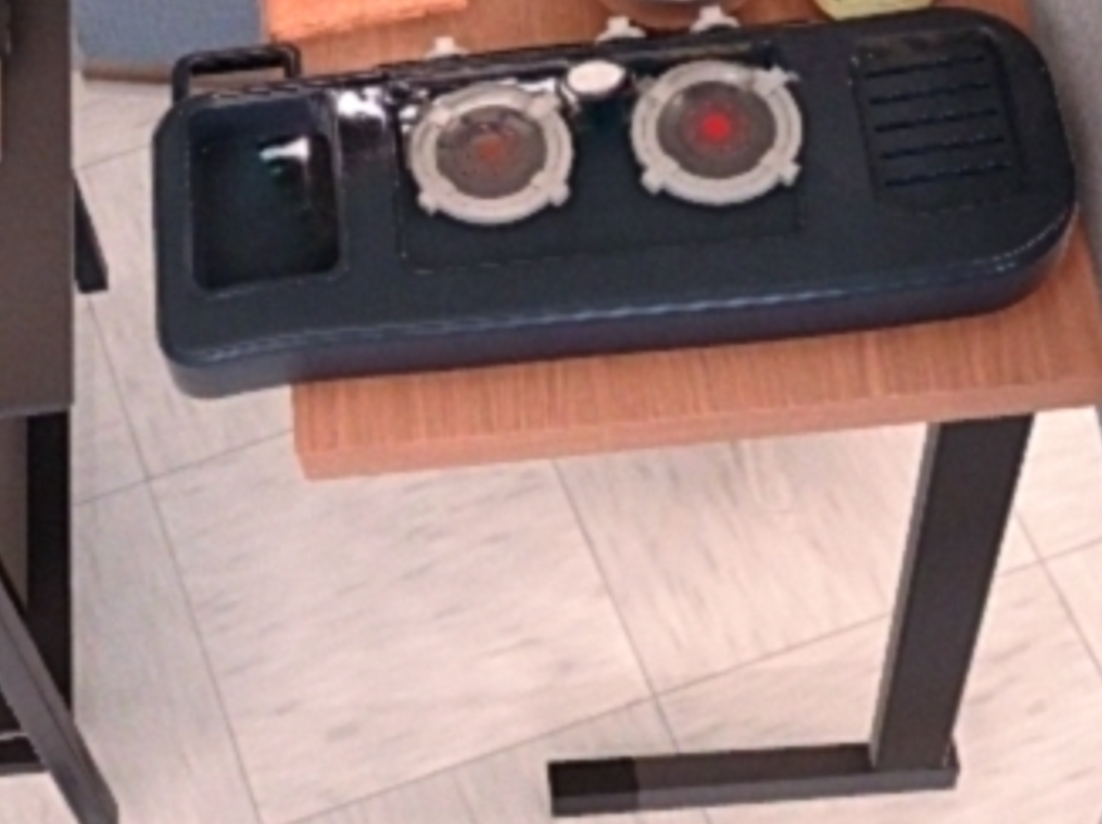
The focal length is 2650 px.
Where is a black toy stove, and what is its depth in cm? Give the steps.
Position in the image: (376, 184)
Opposite edges: (152, 231), (1068, 135)
Size in the image = √((1068 - 152)² + (231 - 135)²) = 921 px
Real size ≈ 45.0 cm
Distance from the camera = focal length · real size / size in the image = 2650 · 45.0 / 921 = 129.5 cm
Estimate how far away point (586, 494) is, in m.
2.050
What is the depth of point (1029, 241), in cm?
125.9
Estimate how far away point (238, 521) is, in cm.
208.3
